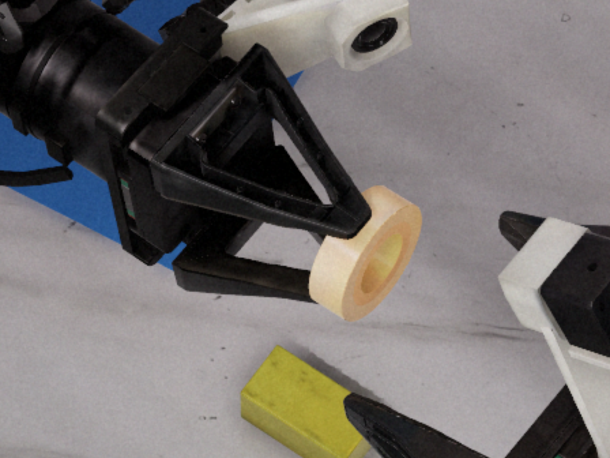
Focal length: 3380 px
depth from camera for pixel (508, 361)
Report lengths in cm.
156 cm
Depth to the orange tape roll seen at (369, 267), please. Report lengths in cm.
130 cm
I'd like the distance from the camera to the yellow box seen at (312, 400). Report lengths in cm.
152 cm
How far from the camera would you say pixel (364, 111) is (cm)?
162 cm
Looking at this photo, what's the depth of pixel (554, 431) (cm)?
121 cm
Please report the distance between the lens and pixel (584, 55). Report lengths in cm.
163 cm
